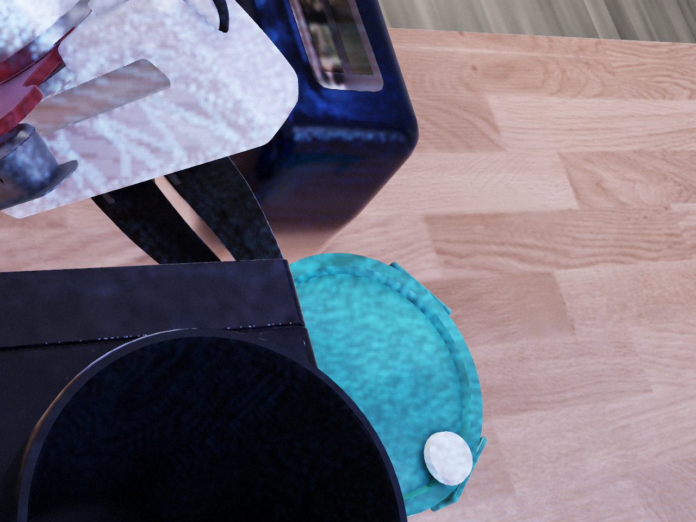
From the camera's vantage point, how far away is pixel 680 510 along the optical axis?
29.81 inches

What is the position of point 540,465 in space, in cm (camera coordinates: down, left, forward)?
(13.5, -12.7, 71.8)

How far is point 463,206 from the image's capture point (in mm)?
791

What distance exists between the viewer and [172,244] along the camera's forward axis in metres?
0.54

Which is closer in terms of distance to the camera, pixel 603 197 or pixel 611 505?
pixel 611 505

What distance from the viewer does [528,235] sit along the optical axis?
31.83 inches

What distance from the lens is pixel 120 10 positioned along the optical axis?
43.0cm

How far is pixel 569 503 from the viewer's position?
0.71 meters

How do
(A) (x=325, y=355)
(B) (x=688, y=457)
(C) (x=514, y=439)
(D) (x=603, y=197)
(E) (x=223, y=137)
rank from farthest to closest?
(D) (x=603, y=197) > (B) (x=688, y=457) > (C) (x=514, y=439) > (A) (x=325, y=355) > (E) (x=223, y=137)

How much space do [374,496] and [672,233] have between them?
0.69 metres

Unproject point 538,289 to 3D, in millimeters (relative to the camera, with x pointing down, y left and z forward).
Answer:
(20, -138, 789)

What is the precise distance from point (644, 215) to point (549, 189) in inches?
3.69

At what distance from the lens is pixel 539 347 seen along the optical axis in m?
0.76

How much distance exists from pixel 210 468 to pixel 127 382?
5.4 centimetres

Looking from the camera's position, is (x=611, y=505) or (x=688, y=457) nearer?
(x=611, y=505)

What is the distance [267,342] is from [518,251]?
1.879ft

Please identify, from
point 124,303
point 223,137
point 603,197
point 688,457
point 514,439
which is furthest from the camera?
point 603,197

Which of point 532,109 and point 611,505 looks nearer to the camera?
point 611,505

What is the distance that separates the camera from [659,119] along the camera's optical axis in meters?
0.95

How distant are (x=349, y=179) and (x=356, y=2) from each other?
0.10 metres

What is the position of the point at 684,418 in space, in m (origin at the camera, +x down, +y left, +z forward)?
(0.116, -0.248, 0.799)

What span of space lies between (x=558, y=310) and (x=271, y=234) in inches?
12.88

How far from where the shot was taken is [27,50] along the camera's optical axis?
0.45 m
